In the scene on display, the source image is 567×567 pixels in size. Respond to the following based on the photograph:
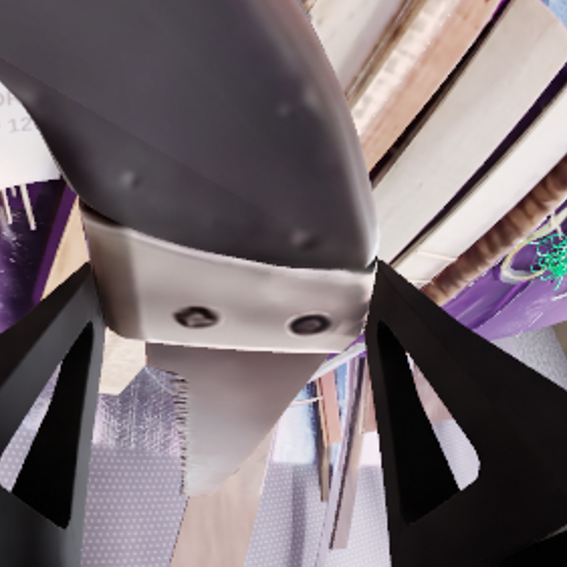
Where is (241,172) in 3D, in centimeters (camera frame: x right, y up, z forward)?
(-0.6, 1.6, 6.3)

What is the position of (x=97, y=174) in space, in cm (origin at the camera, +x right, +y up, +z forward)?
(-2.8, 1.6, 6.0)

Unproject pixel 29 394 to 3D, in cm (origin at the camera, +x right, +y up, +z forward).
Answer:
(-4.0, -2.0, 6.3)

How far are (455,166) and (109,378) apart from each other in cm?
38.8

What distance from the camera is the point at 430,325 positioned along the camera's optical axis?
7.8cm

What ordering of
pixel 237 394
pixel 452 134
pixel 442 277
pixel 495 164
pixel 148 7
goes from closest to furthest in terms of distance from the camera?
pixel 148 7 < pixel 237 394 < pixel 452 134 < pixel 495 164 < pixel 442 277

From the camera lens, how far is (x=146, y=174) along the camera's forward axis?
6.2 cm

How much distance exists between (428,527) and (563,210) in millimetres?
420

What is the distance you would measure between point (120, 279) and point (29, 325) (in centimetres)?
2.2

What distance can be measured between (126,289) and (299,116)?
5.4cm

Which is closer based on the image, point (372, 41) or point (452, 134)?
point (372, 41)

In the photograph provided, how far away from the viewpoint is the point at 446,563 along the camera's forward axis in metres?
0.067

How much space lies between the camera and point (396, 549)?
0.294ft

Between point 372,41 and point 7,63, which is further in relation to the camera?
point 372,41

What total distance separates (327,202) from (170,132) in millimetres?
28

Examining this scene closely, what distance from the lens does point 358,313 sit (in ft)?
0.341

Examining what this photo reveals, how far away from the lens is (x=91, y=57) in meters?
0.045

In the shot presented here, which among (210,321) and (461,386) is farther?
(210,321)

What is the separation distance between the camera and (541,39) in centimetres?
19.4

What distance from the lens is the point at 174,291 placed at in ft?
0.297

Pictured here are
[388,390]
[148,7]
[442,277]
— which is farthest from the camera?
[442,277]

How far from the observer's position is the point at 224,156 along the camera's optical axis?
6.0 centimetres

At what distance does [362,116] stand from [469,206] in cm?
14.6
